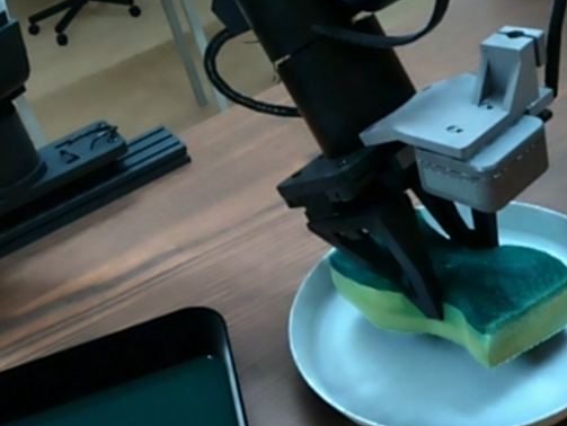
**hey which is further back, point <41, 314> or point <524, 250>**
point <41, 314>

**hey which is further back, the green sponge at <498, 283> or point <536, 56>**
the green sponge at <498, 283>

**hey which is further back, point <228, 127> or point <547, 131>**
point <228, 127>

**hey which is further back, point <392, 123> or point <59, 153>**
point <59, 153>

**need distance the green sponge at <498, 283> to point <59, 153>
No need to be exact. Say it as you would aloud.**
forty-two centimetres

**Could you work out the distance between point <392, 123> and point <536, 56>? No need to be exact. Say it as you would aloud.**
seven centimetres

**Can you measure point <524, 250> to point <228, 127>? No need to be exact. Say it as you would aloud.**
thirty-eight centimetres

